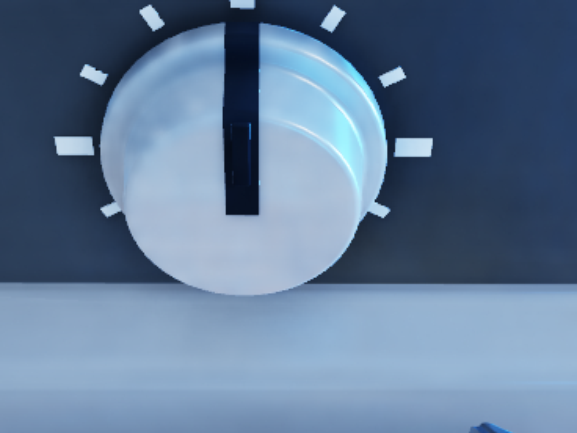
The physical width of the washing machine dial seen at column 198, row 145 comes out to 0.049 meters.
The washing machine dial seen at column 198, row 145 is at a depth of 0.148 meters.
